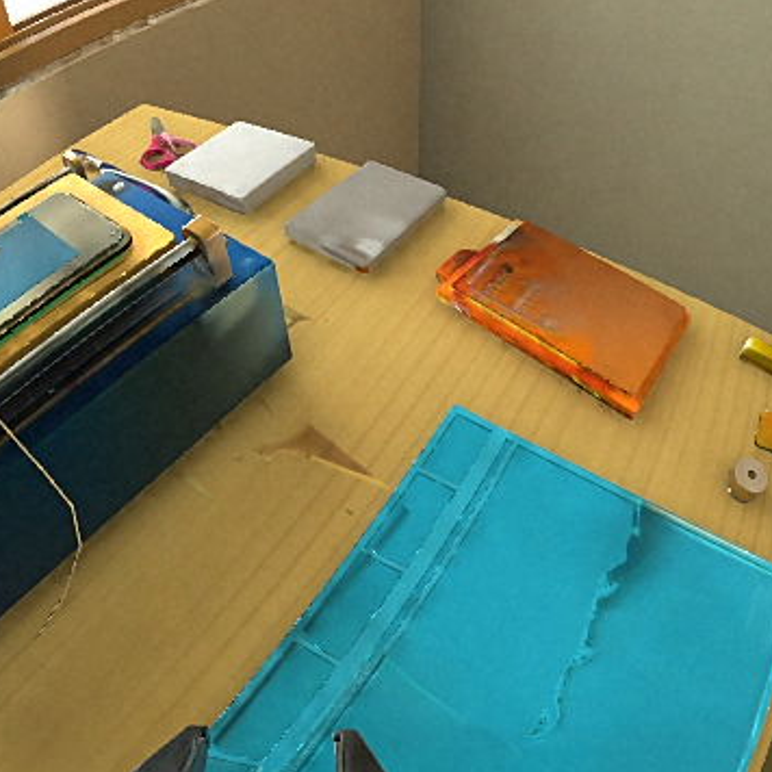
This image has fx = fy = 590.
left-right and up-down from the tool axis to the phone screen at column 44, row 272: left 0.119 m, up 0.055 m
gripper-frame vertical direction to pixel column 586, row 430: down
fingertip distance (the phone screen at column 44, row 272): 0.218 m
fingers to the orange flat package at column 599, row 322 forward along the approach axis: 0.263 m
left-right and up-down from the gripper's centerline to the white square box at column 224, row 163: left 0.080 m, up 0.108 m
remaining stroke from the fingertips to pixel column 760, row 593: 0.120 m
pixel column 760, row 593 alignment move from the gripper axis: right 0.233 m, down 0.099 m
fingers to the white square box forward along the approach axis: 0.428 m
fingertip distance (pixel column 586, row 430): 0.270 m
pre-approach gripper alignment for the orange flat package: right 0.176 m, up 0.011 m
